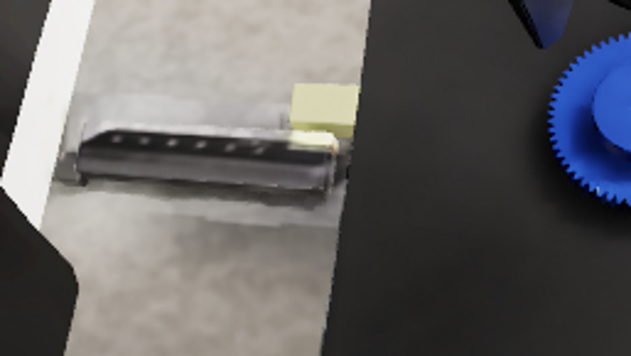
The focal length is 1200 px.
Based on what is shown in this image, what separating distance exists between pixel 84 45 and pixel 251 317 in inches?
18.23

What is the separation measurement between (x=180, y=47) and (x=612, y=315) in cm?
122.9

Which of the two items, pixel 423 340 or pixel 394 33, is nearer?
pixel 423 340

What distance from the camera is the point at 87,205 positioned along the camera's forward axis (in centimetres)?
154.6

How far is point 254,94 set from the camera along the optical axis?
1.536 m

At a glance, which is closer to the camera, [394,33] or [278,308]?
[394,33]

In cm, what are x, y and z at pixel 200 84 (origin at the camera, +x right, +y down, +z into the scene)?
(-15.1, -12.2, 156.0)

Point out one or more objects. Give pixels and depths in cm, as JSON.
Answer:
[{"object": "power strip", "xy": [251, 153], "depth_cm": 147.1}]

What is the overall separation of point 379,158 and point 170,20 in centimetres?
119.6

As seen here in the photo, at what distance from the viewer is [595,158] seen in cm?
41.5

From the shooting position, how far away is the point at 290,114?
4.786 feet

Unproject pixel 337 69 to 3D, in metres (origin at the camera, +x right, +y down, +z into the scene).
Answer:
(0.027, -0.136, 1.518)

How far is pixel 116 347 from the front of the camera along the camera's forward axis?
1.473 m

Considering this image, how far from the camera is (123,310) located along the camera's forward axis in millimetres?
1486

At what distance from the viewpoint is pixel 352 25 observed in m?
1.532

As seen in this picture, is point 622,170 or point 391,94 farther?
point 391,94

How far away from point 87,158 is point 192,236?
0.175m

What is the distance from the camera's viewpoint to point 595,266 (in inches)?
16.31
